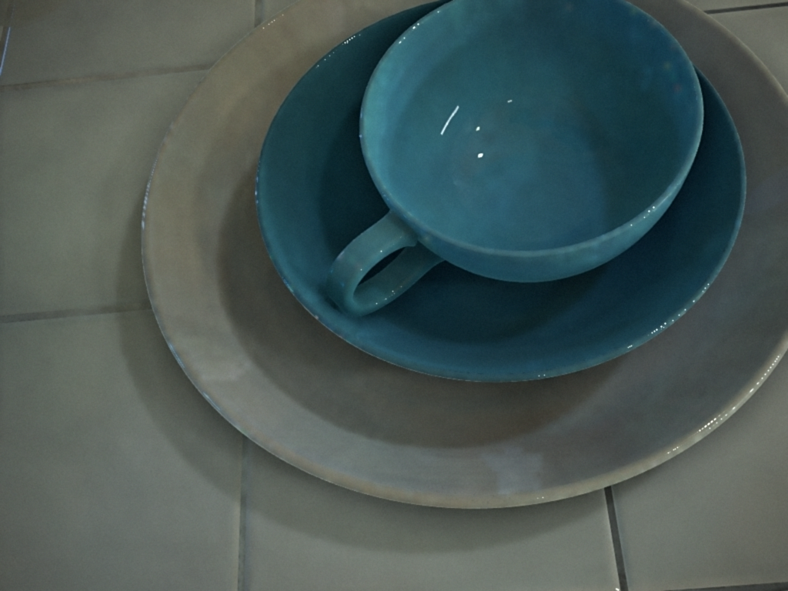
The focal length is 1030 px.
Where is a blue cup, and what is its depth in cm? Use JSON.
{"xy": [584, 110], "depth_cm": 35.1}
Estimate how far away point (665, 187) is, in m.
0.314
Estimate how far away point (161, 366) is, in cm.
34.9
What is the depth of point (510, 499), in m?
0.278
